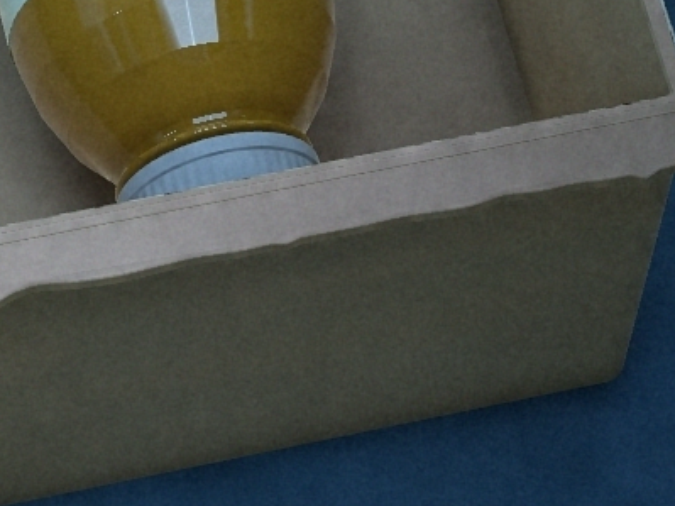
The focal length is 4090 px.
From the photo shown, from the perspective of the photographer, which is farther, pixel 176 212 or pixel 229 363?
pixel 229 363

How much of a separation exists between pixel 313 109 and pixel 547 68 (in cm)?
5.2

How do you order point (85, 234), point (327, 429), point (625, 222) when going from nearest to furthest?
point (85, 234), point (625, 222), point (327, 429)

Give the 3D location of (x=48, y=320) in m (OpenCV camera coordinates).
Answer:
(-0.053, 0.012, 0.749)

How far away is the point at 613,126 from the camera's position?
28.97 inches

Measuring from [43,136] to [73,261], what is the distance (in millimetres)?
136

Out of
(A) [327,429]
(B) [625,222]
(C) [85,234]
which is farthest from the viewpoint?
(A) [327,429]

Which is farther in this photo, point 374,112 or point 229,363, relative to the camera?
point 374,112

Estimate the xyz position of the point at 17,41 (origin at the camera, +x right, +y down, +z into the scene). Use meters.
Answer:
(-0.064, -0.042, 0.817)

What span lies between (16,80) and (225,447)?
0.096 meters

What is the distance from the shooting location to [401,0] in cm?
87.2

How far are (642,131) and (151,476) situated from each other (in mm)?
143

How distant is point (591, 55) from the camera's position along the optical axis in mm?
796

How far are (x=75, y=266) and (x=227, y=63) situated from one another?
90 millimetres

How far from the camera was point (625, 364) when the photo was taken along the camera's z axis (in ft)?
2.757

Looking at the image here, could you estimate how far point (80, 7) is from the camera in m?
0.800

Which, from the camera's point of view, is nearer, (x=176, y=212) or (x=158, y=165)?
(x=176, y=212)

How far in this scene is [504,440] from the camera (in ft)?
2.726

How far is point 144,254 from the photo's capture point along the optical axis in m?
0.721

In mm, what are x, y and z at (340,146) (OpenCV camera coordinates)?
(1, -22, 855)

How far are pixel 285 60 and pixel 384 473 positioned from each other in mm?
88

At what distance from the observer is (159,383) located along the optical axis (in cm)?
78.5

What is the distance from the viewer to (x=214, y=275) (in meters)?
0.749
